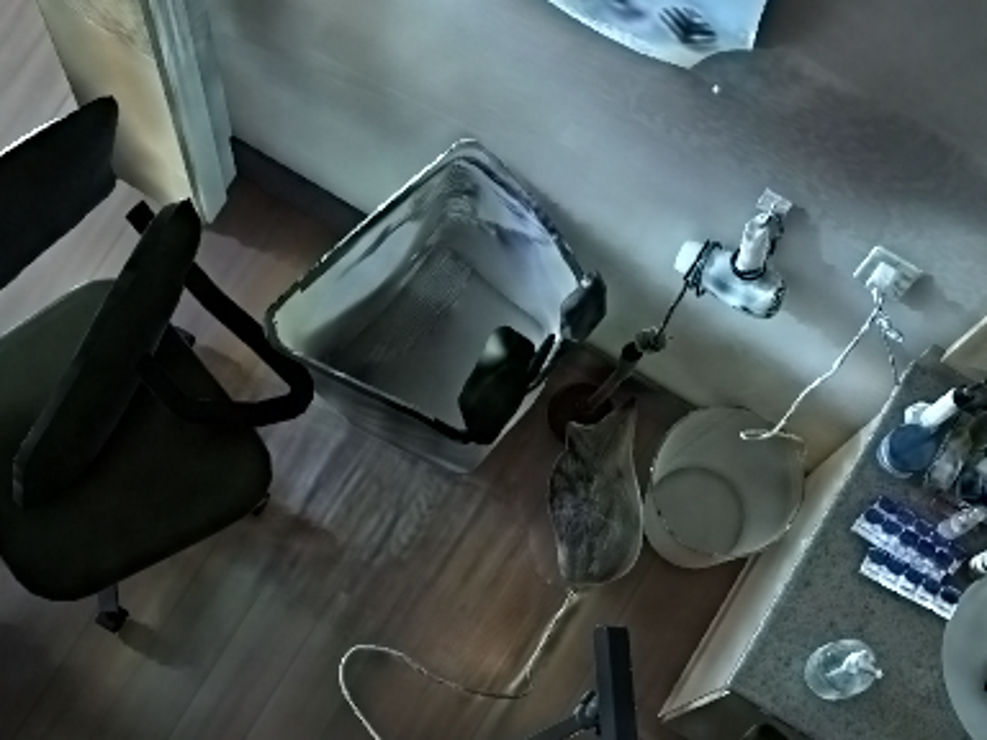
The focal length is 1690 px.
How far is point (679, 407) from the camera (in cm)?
320.6
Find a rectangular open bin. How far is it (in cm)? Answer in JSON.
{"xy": [368, 317], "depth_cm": 301.2}
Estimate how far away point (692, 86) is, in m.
2.132
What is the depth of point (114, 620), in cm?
320.6
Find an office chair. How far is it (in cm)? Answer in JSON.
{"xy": [42, 422], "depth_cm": 267.8}
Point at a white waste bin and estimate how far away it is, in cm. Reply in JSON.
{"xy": [741, 494], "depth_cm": 333.2}
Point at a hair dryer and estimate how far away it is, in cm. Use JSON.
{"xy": [749, 286], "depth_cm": 244.7}
